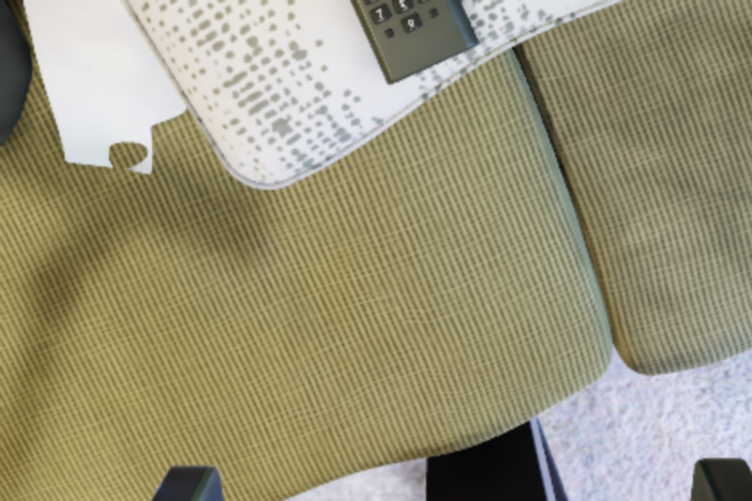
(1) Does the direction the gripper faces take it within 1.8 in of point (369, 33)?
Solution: no
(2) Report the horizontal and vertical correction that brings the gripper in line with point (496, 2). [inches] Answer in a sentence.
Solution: Aligning the claw with point (496, 2) in the gripper's own frame takes 0.8 in right and 2.0 in up.
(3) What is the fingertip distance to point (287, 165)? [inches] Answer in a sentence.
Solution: From the fingertips, the distance to point (287, 165) comes to 15.4 in.
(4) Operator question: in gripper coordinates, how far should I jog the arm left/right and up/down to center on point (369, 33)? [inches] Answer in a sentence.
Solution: The in-plane displacement from the gripper axis to point (369, 33) amounts to 1.9 in left and 1.5 in up.
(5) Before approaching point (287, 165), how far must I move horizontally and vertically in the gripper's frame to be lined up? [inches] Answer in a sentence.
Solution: To line the gripper up with point (287, 165) in its own frame, it should move 4.1 in left and 1.7 in down.
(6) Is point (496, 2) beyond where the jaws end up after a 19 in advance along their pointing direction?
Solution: no
